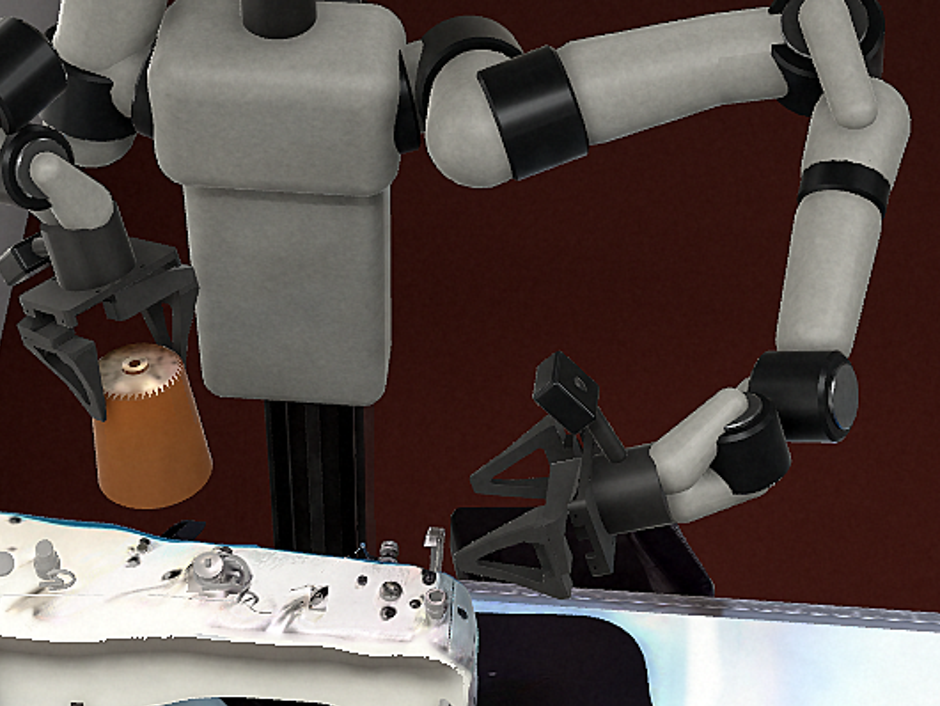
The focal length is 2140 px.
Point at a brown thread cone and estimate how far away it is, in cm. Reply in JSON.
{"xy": [158, 440], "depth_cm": 154.8}
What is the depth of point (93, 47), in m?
1.698
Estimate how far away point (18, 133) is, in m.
1.432
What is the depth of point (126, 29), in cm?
168.8
